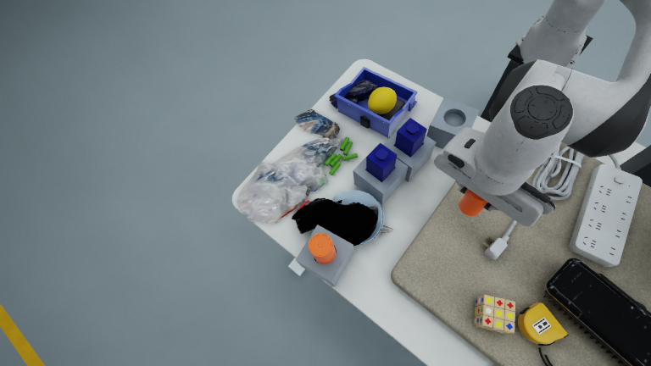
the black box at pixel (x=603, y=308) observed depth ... 61.6 centimetres.
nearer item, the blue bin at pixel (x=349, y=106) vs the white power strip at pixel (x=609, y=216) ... The white power strip.
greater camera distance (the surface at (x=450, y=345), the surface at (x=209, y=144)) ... The surface at (x=209, y=144).
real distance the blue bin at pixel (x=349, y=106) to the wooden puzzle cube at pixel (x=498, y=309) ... 58.3 centimetres.
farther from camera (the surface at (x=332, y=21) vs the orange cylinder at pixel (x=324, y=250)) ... The surface at (x=332, y=21).
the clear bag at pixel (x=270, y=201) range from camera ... 87.2 centimetres.
